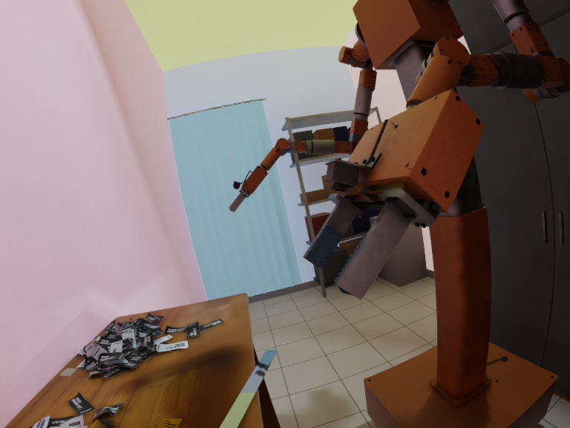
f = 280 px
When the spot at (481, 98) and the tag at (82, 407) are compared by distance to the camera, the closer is the tag at (82, 407).
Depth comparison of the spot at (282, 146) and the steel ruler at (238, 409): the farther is the spot at (282, 146).
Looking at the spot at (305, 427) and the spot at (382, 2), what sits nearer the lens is the spot at (382, 2).
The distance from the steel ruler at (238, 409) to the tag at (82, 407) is 33.4 cm.
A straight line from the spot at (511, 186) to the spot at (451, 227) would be 56.0 cm long.
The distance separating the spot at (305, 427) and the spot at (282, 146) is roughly 124.2 cm.
